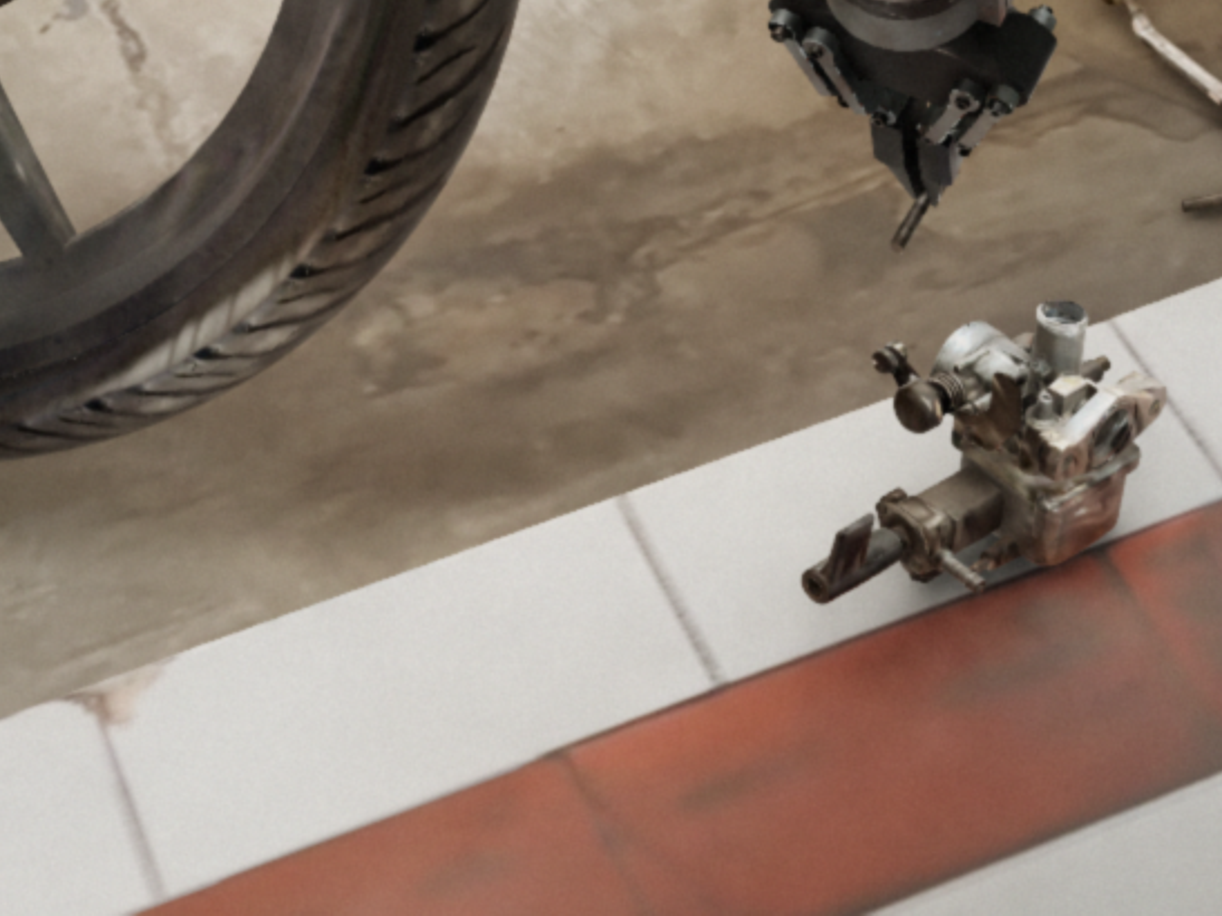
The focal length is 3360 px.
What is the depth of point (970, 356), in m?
1.21
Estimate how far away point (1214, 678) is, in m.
1.18
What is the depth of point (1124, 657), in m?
1.19
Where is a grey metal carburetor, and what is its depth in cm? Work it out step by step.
Location: (1071, 441)
Endpoints: (946, 342), (1004, 564)
Apparent size = √((1004 − 946)² + (564 − 342)²) = 229 px
Actual size ≈ 8.3 cm
Depth = focal length × actual size / apparent size = 3360 × 8.3 / 229 = 121.8 cm
